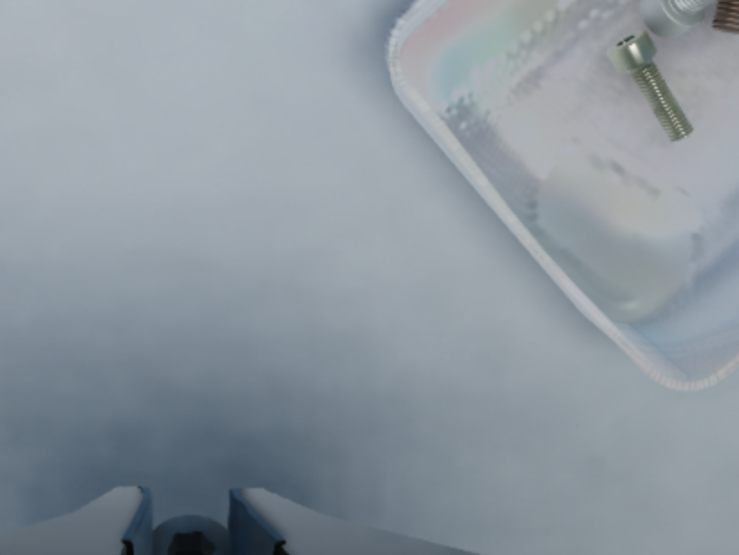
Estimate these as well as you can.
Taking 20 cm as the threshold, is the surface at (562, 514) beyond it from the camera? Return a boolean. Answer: true
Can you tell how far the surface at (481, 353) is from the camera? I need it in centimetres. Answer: 37.6 cm
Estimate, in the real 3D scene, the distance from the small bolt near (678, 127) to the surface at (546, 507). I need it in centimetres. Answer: 9.6 cm
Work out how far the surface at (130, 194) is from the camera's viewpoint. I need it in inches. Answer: 14.2 in
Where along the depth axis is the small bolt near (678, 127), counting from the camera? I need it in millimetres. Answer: 369 mm
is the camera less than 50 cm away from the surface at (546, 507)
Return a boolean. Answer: true
